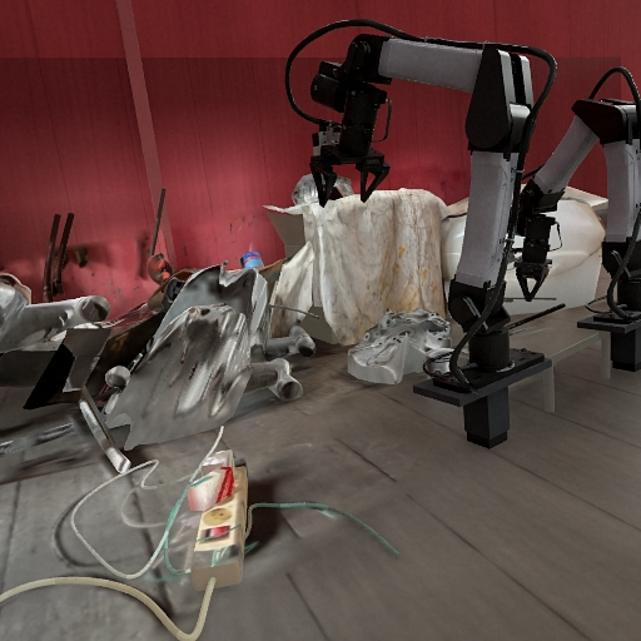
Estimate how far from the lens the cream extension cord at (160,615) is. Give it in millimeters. about 576 mm
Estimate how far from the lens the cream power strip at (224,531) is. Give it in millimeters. about 675 mm
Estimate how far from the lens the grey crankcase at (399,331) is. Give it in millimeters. about 1358 mm
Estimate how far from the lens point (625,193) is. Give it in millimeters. about 1059 mm
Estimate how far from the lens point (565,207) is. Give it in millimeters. about 1594 mm
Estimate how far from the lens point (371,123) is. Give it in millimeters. about 913 mm
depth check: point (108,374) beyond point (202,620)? yep
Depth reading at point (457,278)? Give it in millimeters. about 836 mm
